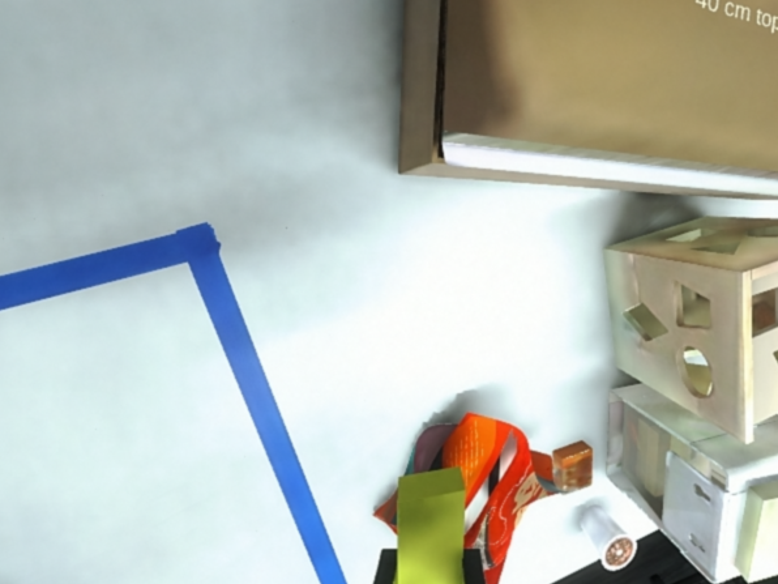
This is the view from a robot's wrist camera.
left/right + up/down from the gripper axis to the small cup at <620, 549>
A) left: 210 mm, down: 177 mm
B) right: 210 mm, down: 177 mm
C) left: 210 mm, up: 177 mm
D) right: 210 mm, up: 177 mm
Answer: B
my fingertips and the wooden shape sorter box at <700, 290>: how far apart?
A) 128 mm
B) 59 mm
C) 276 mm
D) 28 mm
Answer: C
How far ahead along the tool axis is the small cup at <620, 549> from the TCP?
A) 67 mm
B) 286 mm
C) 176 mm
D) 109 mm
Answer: B
